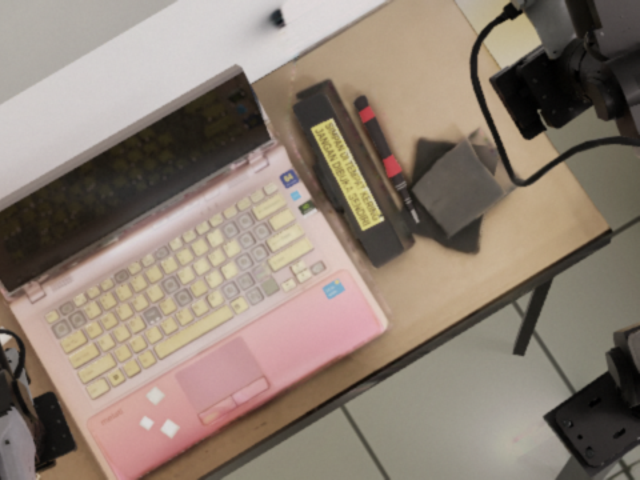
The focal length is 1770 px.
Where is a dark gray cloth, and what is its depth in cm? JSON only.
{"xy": [475, 230], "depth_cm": 191.5}
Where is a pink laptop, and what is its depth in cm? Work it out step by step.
Pixel: (130, 304)
Edges: (38, 356), (313, 197)
Span in pixels = √((313 - 38)² + (356 - 197)²) = 318 px
Real span ≈ 34.3 cm
Depth = focal length · real span / span in pixels = 1770 · 34.3 / 318 = 190.9 cm
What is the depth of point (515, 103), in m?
1.557
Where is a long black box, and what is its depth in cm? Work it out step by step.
Pixel: (340, 175)
Edges: (303, 100), (386, 263)
Span in pixels = √((386 - 303)² + (263 - 100)²) = 183 px
Real span ≈ 20.7 cm
Depth = focal length · real span / span in pixels = 1770 · 20.7 / 183 = 200.2 cm
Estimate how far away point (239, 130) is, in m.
1.851
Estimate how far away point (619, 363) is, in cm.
172.4
